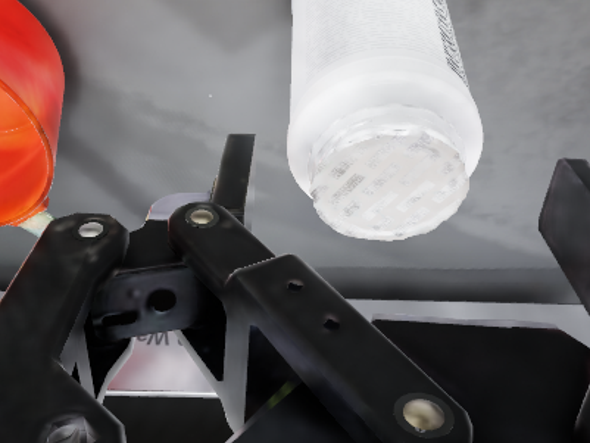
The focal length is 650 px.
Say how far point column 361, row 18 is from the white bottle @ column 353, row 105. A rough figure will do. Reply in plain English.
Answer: It comes to 3 cm.
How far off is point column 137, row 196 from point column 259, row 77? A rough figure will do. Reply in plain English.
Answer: Roughly 9 cm in a straight line.
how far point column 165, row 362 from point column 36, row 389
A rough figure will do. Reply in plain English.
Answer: Looks like 24 cm.
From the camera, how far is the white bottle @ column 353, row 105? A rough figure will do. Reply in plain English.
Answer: Its depth is about 16 cm.
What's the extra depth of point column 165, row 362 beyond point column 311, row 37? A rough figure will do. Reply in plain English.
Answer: The gap is 13 cm.
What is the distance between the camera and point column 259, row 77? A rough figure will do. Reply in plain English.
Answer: That's 27 cm.
